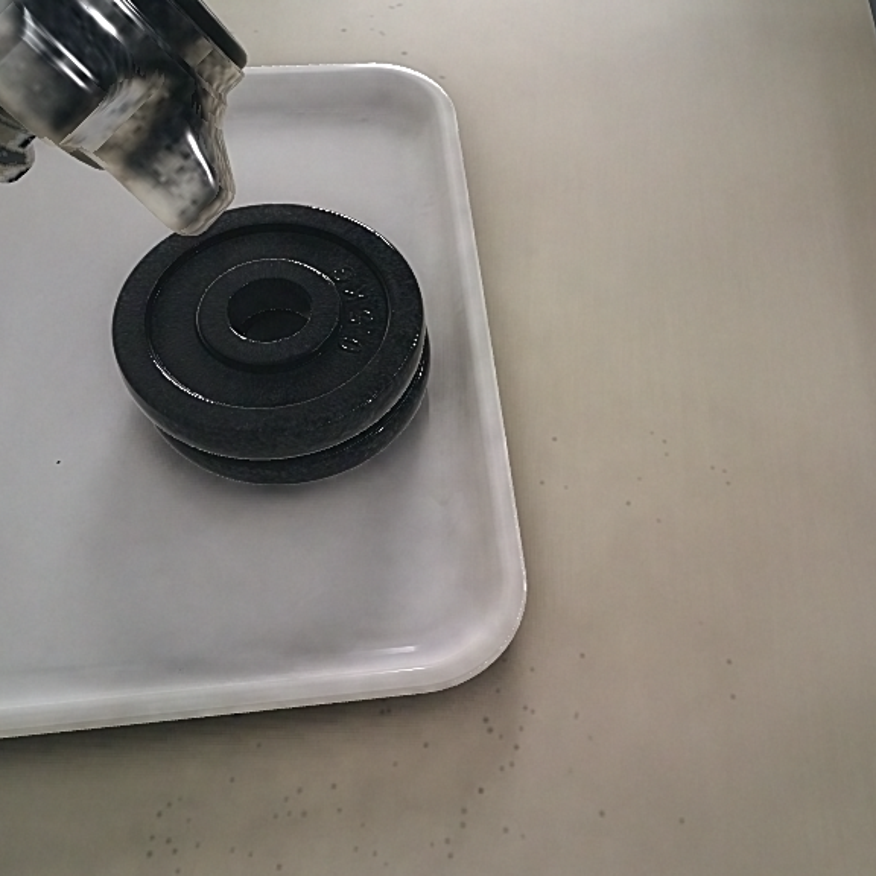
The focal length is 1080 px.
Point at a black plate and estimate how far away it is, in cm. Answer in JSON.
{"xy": [207, 358], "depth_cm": 32.3}
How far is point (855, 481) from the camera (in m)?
0.349
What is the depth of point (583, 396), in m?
0.362
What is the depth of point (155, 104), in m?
0.098
